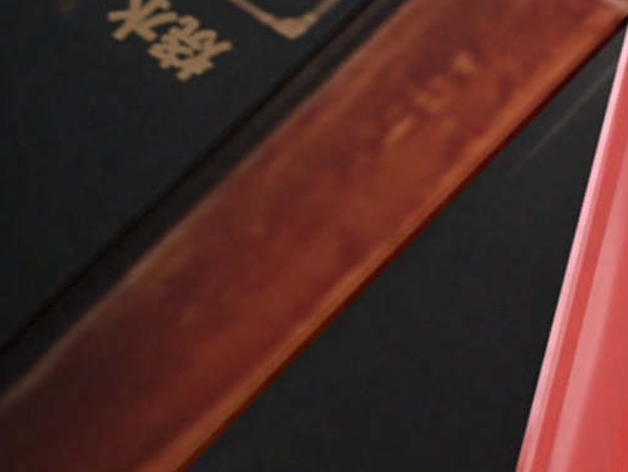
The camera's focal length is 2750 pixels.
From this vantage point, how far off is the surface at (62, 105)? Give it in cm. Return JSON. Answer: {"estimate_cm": 45.0}
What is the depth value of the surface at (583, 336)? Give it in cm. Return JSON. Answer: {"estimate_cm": 35.6}
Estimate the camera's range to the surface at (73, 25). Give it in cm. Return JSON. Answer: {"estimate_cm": 45.9}
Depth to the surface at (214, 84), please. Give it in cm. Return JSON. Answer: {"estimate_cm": 45.0}
